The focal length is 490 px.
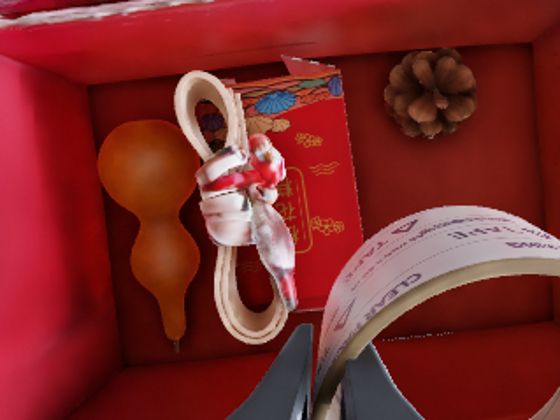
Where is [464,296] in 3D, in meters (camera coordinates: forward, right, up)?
(0.289, 0.115, -0.053)

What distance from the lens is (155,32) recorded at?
0.217 m

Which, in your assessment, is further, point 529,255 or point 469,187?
point 469,187

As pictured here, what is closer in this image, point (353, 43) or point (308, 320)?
point (353, 43)

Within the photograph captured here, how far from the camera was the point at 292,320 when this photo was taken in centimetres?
30.1

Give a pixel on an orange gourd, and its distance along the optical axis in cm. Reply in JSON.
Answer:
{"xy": [141, 171], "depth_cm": 25.4}

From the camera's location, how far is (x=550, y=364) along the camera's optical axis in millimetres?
226

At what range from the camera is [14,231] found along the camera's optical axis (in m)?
0.228

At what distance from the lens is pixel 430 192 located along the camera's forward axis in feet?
0.945

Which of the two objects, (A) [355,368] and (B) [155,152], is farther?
(B) [155,152]

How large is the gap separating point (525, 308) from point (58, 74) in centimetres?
30.1

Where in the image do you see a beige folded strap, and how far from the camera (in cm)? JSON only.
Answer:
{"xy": [236, 215], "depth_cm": 21.6}

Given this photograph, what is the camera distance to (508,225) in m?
0.105

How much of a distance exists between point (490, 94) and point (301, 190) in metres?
0.133

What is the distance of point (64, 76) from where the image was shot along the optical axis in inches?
11.08

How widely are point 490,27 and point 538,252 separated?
0.678 feet

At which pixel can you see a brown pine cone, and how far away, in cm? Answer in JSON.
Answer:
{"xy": [423, 106], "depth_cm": 25.1}

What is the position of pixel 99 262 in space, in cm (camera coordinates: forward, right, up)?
(29.9, -10.4, -3.1)

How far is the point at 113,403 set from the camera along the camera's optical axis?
0.262 metres

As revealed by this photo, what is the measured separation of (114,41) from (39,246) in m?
0.102
